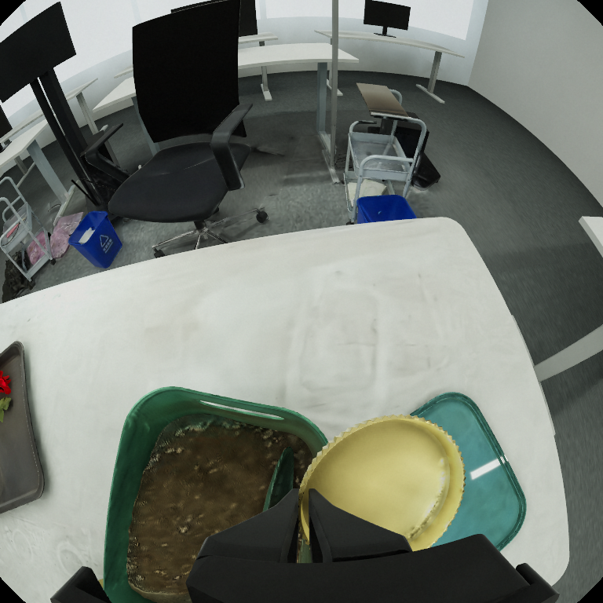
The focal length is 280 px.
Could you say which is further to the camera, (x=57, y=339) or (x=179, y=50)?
(x=179, y=50)

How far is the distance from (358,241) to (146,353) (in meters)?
0.38

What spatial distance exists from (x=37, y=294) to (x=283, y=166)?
1.63 metres

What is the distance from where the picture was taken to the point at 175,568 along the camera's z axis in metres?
0.16

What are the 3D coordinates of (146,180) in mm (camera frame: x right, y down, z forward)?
(-595, -466, 899)

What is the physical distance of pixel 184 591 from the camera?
15.6 centimetres

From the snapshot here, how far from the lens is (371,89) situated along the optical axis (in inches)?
39.52

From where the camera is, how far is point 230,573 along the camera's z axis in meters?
0.04

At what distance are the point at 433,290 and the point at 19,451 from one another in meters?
0.76

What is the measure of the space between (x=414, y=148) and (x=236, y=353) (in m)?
1.60

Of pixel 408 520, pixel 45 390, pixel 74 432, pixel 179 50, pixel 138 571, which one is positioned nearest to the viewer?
pixel 408 520

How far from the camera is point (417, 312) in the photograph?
0.39 m

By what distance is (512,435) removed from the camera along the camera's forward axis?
287 mm

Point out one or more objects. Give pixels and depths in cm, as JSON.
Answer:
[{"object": "office chair", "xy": [173, 89], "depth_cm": 76.1}, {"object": "blue bin", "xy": [94, 240], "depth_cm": 116.6}, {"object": "green soil box", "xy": [136, 445], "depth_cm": 18.9}, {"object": "trolley", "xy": [378, 160], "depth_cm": 123.5}]

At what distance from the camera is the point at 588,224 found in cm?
51.7

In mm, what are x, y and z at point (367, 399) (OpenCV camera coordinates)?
(82, 121, 329)

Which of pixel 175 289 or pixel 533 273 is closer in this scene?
pixel 175 289

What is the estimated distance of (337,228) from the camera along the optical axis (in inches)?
18.41
